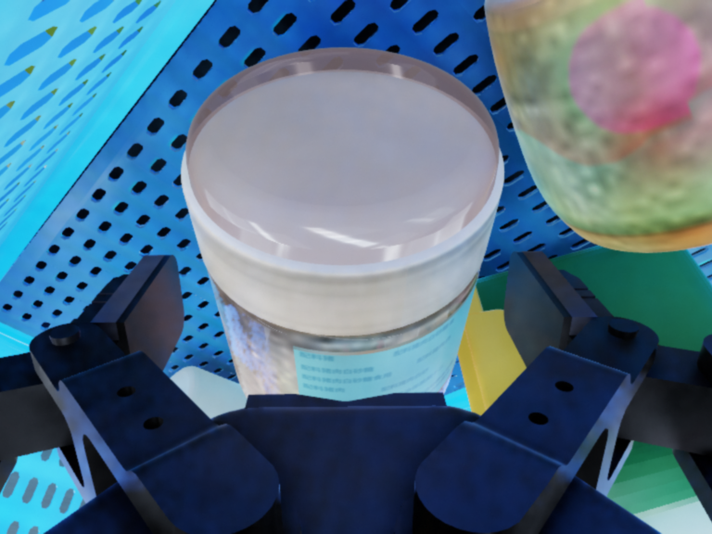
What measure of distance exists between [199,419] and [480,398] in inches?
4.06

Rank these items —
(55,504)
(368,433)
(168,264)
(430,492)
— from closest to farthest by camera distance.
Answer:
(430,492)
(368,433)
(168,264)
(55,504)

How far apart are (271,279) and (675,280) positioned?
119 millimetres

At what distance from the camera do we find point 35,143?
12.1 cm

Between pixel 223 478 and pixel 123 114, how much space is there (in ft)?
0.41

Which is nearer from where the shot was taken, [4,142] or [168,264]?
[4,142]

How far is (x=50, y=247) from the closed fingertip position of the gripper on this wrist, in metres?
0.12

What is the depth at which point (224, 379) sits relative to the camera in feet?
0.80

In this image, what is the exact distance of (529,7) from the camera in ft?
0.30

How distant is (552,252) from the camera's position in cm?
18.9

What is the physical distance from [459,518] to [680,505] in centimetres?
10.9

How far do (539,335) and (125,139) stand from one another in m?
0.12

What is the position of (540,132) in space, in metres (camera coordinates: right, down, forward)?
(0.034, -0.025, 0.106)

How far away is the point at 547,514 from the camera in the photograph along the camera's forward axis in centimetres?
6.5

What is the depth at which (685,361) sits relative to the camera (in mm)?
105

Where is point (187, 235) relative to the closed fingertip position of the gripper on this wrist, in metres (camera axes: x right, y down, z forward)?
(-0.053, -0.013, 0.036)

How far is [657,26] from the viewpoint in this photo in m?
0.08

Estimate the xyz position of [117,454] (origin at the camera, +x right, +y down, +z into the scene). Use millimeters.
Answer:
(-29, 23, 68)

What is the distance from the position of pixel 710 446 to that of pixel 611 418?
3.3 centimetres

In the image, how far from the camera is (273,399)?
0.09 m

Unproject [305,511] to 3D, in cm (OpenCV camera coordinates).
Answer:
(-0.6, 2.9, 6.8)

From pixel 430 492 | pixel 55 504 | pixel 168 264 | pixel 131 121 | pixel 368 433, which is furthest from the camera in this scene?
pixel 55 504

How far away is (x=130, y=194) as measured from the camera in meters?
0.18

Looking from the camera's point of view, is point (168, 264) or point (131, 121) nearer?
point (168, 264)

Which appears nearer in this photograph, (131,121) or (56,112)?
(56,112)

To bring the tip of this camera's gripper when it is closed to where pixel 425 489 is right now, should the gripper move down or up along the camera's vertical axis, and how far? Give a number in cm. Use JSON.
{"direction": "down", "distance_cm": 2.1}

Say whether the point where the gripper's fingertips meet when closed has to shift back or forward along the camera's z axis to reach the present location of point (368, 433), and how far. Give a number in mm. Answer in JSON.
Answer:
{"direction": "back", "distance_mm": 73}
